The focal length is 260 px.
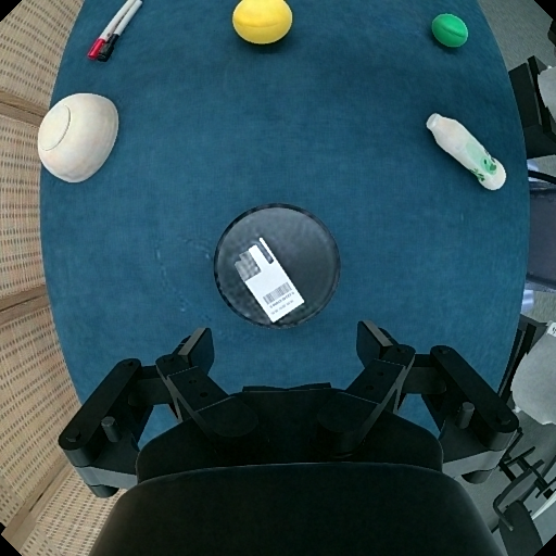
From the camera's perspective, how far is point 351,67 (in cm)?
22.0

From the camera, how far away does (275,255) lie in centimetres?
16.2

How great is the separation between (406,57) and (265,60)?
178 mm

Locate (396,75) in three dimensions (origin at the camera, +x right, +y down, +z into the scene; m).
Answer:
(0.141, -0.240, 0.220)

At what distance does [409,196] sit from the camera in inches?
9.86

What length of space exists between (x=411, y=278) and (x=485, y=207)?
5.87 inches

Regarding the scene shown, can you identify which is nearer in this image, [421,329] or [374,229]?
[374,229]

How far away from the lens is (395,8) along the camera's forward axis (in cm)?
19.3

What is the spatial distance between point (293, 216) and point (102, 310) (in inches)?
10.55

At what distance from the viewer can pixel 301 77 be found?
22.4cm

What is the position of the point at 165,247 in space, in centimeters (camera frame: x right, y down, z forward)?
(-12.0, -3.3, 25.9)

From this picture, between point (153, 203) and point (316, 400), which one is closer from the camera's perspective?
point (316, 400)

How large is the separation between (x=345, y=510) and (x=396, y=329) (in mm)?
297

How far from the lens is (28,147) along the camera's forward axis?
1.286 feet

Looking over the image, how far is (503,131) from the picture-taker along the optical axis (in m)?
0.23

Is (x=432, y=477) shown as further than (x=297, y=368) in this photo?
No

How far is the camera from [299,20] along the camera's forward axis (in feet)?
0.67
